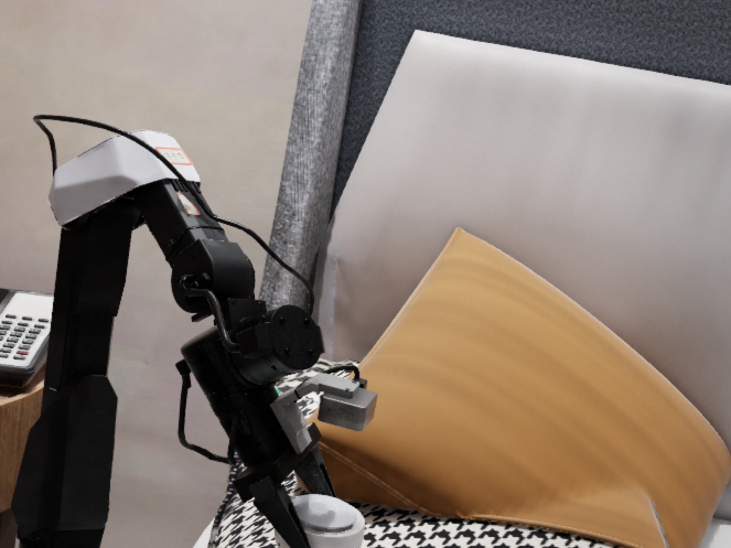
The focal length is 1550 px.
Q: am i right that the orange-brown pillow at pixel (479, 398) is further from camera than pixel (411, 287)
True or false?
A: False
Q: please estimate depth for pixel (529, 532)
(Unit: m) Number only.
A: 1.6
Q: Give the depth of pixel (130, 262) relative to the camera. (Unit: m) Number only.
A: 2.2
Q: Check whether the distance from the camera to pixel (318, 120) exceeds 4 m. True or false?
A: False
Q: Which object has the greater depth, pixel (441, 366) or pixel (2, 384)?
A: pixel (2, 384)
Q: What's the camera's distance to pixel (698, 73)? (Unit: m) Number only.
A: 1.9
Q: Can you estimate how far the orange-brown pillow at pixel (479, 398) is from pixel (318, 120)? (Unit: m) Number only.
A: 0.5
